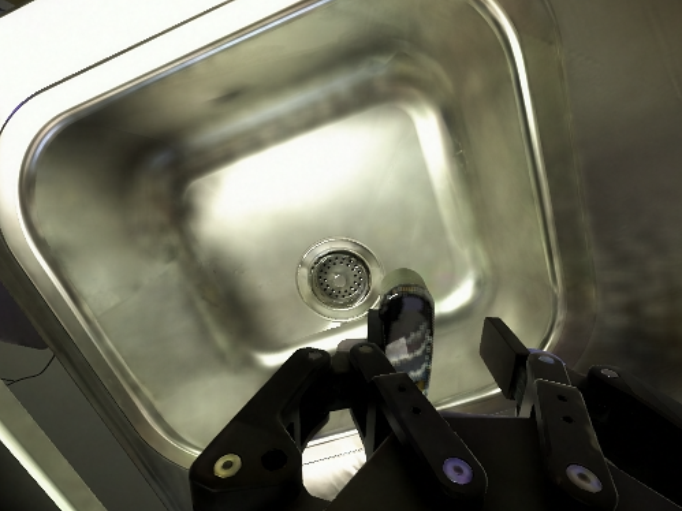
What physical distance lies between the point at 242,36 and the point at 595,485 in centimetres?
29.5

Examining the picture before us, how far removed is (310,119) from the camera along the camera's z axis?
0.392 metres

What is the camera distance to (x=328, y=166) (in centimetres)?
40.5

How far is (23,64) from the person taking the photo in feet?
0.860

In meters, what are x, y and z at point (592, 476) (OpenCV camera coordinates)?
(0.051, 0.045, 0.059)

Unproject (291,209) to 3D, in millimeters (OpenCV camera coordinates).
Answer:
(-60, -56, 422)

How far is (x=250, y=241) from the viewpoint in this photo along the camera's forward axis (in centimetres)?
43.5

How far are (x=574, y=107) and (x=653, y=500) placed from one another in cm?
25.8

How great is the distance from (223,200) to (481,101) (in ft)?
1.014

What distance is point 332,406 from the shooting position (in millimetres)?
111

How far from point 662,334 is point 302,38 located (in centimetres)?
39.6

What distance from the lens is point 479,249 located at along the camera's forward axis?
0.396 meters

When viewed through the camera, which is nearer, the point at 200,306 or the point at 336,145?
the point at 336,145

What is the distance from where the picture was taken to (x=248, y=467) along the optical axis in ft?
0.219

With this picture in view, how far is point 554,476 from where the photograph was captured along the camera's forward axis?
60 millimetres

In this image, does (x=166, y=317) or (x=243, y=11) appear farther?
(x=166, y=317)

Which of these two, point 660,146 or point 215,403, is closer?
point 660,146

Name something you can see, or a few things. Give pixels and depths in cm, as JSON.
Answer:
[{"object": "sink strainer", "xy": [339, 276], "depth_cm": 45.0}]
